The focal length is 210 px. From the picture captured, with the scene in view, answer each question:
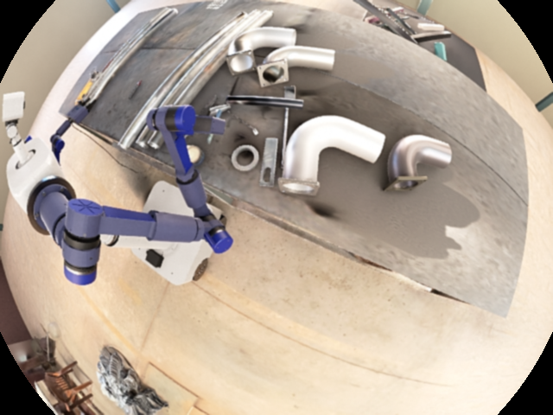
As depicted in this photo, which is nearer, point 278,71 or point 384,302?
point 278,71

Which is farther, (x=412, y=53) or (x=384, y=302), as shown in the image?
(x=384, y=302)

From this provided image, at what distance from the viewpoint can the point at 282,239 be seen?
1507 millimetres

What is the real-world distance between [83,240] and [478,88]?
5.701 ft

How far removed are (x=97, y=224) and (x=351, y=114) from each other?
79.3 cm

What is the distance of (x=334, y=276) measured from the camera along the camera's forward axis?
4.696 ft

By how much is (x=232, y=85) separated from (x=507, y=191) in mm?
1352

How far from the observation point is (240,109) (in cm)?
69.2

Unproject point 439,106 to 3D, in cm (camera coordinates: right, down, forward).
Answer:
(71.2, -44.0, 64.1)

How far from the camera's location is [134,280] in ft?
5.04

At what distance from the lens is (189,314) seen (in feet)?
4.78

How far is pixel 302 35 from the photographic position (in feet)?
2.46

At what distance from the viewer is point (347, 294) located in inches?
55.10

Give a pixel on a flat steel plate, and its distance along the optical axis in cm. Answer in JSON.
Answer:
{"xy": [270, 147], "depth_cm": 64.9}

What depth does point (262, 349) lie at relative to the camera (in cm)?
137.1

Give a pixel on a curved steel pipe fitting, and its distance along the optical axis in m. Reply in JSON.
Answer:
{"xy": [402, 152], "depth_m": 0.527}

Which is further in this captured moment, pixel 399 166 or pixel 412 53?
pixel 412 53

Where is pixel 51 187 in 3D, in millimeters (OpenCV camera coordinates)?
(-558, -50, 298)

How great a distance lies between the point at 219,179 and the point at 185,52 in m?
0.77
